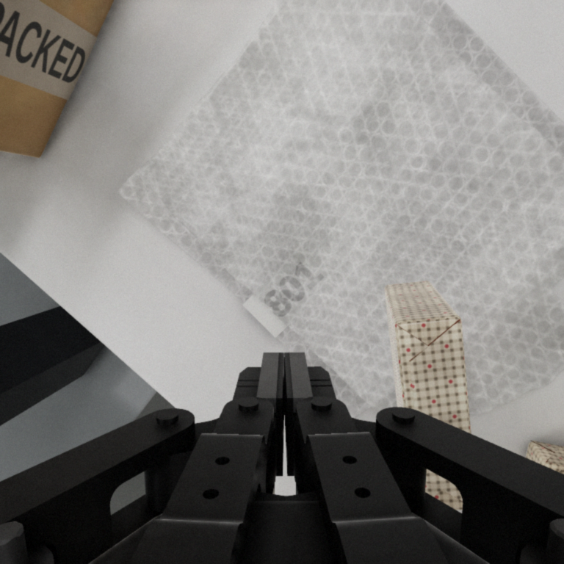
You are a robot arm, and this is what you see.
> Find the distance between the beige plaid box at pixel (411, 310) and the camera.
Maybe 24.6 centimetres.
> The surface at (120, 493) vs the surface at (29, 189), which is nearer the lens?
The nearer one is the surface at (29, 189).
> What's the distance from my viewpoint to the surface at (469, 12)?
30.1 centimetres from the camera.
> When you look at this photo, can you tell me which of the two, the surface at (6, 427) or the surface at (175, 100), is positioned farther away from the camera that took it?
Looks like the surface at (6, 427).
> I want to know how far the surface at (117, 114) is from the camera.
Somewhere near 34.8 centimetres.
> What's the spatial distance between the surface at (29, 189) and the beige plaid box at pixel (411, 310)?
Approximately 30.5 centimetres.
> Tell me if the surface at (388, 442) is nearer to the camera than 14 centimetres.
yes
